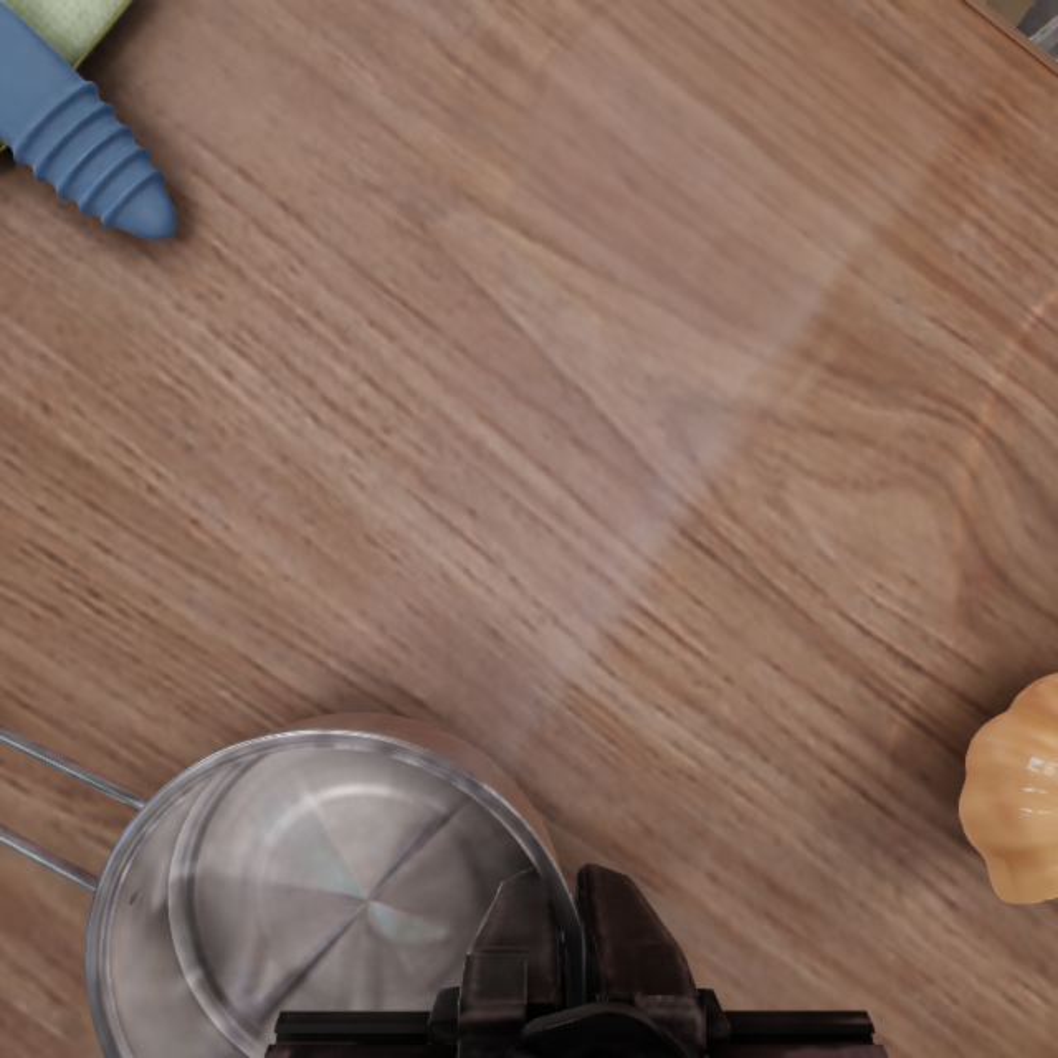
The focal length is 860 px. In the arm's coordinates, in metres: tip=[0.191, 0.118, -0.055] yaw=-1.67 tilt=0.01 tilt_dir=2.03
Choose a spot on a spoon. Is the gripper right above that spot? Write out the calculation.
Spoon: at (85, 136)
Where the gripper would land: (562, 853)
Error right in the picture: about -0.106 m
Error up in the picture: about 0.170 m
Picture right, in the arm's axes = (cos(yaw), sin(yaw)) = (cos(-1.67), sin(-1.67)) = (-0.099, -0.995)
Picture up, in the arm's axes = (-sin(yaw), cos(yaw)) = (0.995, -0.099)
Move = error right * picture right + error up * picture up = -0.106 * (-0.099, -0.995) + 0.170 * (0.995, -0.099) = (0.180, 0.089) m
Target = tip + move = (0.191, 0.118) + (0.180, 0.089) = (0.371, 0.207) m
Length of the move = sqrt(0.180^2 + 0.089^2) = 0.201 m
Lined up (within 0.02 m)? 0.201 >= 0.02, so no
